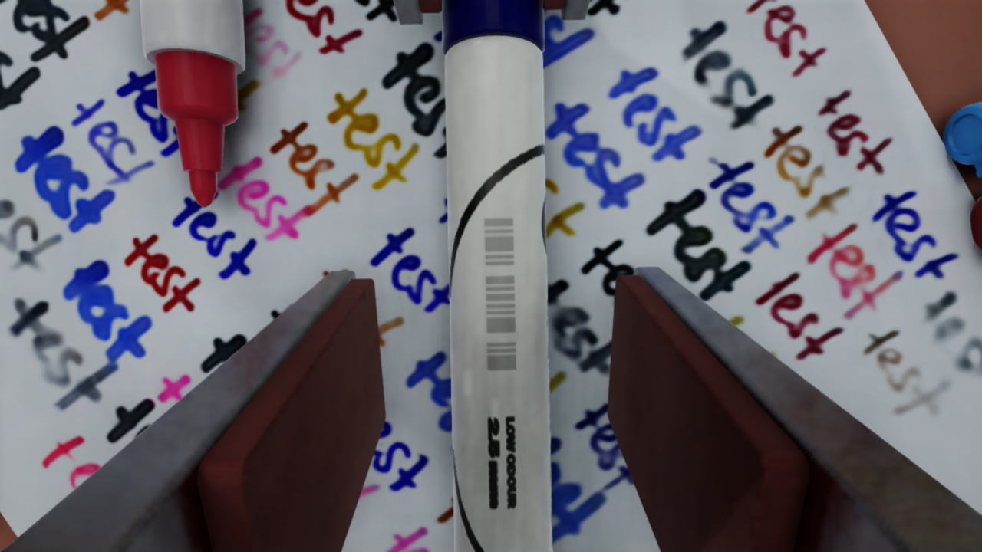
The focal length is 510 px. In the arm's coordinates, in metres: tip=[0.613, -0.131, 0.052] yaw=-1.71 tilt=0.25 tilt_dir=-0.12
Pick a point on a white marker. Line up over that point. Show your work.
White marker: at (504, 65)
Going straight down, the gripper lands at: (495, 331)
Gap right in the picture ≈ 0.002 m
Gap up in the picture ≈ 0.042 m
Picture right, in the arm's axes = (cos(yaw), sin(yaw)) = (cos(-1.71), sin(-1.71)) = (-0.139, -0.990)
Picture up, in the arm's axes = (-sin(yaw), cos(yaw)) = (0.990, -0.139)
Move = gap right × picture right + gap up × picture up = 0.002 × (-0.139, -0.990) + 0.042 × (0.990, -0.139) = (0.041, -0.008) m
New position = tip + move = (0.613, -0.131) + (0.041, -0.008) = (0.654, -0.139) m
Distance to move = √(0.041² + (-0.008)²) = 0.042 m
Lined up before moving (within 0.02 m)? 0.042 ≥ 0.02, so no
